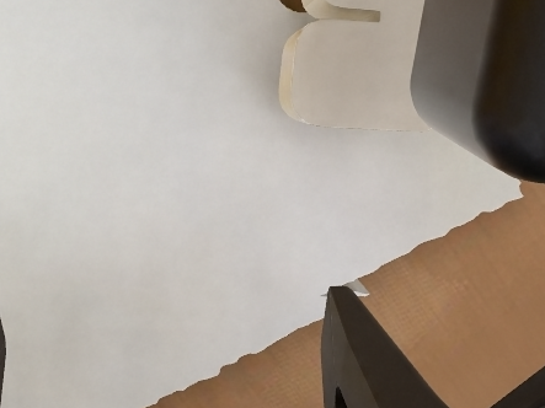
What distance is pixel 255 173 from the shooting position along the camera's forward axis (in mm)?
221

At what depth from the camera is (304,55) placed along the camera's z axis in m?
0.16

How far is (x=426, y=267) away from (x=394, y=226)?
3.7 centimetres

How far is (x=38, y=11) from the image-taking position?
21.1 cm

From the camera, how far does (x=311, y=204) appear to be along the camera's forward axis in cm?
22.4

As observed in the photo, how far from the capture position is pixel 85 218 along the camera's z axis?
0.22 m

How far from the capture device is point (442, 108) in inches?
2.10

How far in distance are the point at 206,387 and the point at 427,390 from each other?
0.552 ft

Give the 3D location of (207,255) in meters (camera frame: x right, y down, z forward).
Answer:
(-0.017, 0.014, 0.223)

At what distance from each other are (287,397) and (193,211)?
0.243 ft

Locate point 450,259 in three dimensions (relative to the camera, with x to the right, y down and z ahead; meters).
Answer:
(0.053, 0.017, 0.258)

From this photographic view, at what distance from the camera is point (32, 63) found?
21.2 centimetres

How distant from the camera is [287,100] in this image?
17.2 cm

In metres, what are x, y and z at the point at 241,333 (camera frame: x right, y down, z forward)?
(-0.008, 0.035, 0.227)

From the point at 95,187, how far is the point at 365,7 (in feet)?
0.29

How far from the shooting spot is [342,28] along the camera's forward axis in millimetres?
164
